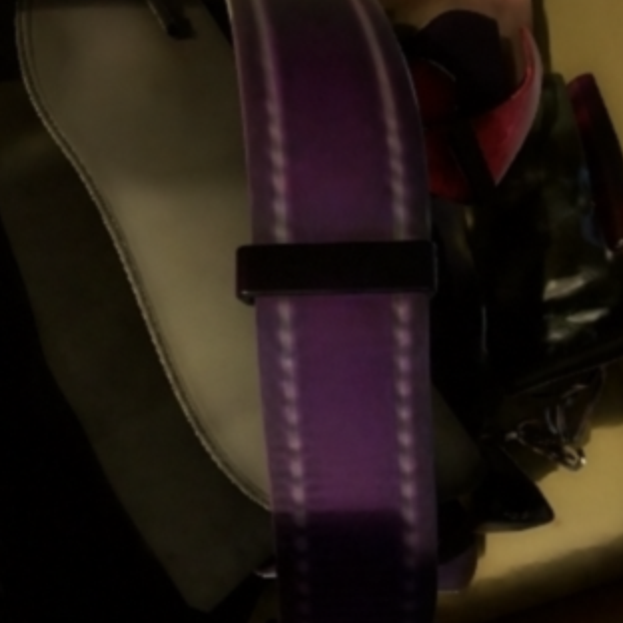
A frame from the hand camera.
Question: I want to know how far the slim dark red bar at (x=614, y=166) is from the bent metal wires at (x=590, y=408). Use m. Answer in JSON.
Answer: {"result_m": 0.095}

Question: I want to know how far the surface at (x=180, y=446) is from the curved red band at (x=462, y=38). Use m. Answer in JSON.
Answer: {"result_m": 0.150}

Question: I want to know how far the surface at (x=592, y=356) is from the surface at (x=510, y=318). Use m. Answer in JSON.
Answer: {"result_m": 0.036}

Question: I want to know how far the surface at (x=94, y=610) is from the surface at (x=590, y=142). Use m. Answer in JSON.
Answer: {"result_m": 0.236}

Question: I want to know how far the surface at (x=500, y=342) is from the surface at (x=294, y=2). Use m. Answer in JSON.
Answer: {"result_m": 0.119}

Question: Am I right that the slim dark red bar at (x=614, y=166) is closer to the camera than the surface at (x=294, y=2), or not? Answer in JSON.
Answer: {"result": false}

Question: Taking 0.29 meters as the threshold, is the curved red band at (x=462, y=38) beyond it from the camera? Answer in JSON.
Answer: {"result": false}

